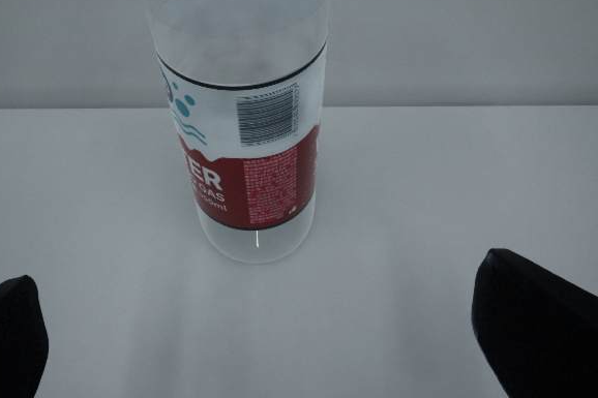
How far across, left or right, is the clear water bottle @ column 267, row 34 from the jaws, in mm? Leave out the unit. Use signs: + is right.
+2
What is the separation between the fingertips and point column 413, row 23, in mm? Leave out the unit.
244
From the tips of the fingers, how far forward along the approach axis is the clear water bottle, in mm? Leave out the unit.
56
Along the line the hand is pointing, how far ahead of the fingertips does point column 353, row 369 lie, in mm? Leave out the unit.
82
left/right distance from the fingertips to point column 159, row 264
Measure in mm. Leave out the unit. Use signs: + is right.
-52
In the wrist view, how should the gripper be shifted to sit in line with point column 353, row 369, in mm? Leave out the unit. Use signs: + is right and up.
(+43, -101)
Give the vertical distance between the gripper's pointing direction and the clear water bottle in the hand-mounted camera view. Measure in mm. Leave out the unit. Count up as positive.
+52
how far till the fingertips are even with point column 159, row 264
Measure in mm. Leave out the unit.
136
